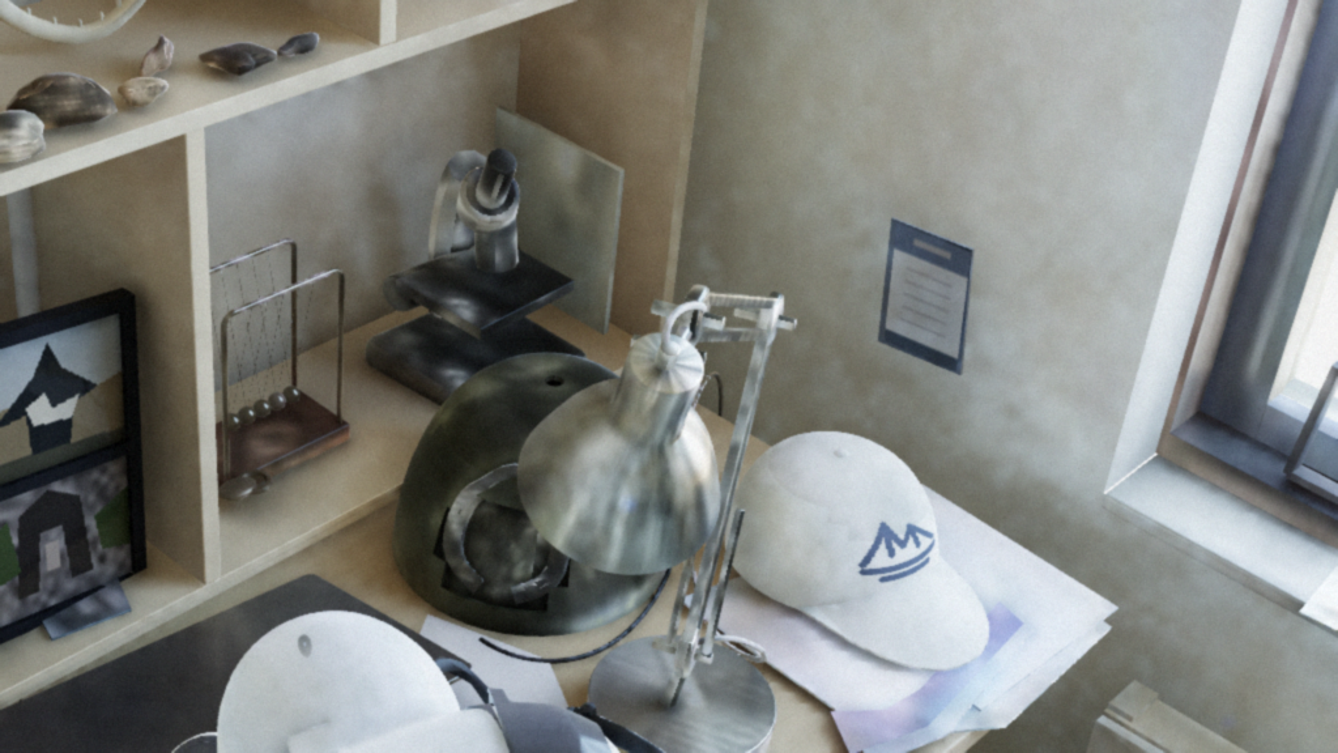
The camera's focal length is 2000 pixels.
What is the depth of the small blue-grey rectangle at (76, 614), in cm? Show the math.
Actual size ≈ 7.6 cm
Endpoints: (45, 629), (124, 593)
Size in the image = √((124 − 45)² + (629 − 593)²) = 87 px
Depth = focal length × actual size ÷ size in the image = 2000 × 7.6 ÷ 87 = 174.7 cm
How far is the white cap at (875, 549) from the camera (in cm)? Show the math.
Actual size ≈ 25.8 cm
Endpoints: (743, 475), (985, 611)
Size in the image = √((985 − 743)² + (611 − 475)²) = 278 px
Depth = focal length × actual size ÷ size in the image = 2000 × 25.8 ÷ 278 = 185.6 cm
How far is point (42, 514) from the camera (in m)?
1.68
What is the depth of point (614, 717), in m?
1.68
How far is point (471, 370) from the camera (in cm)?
206.0
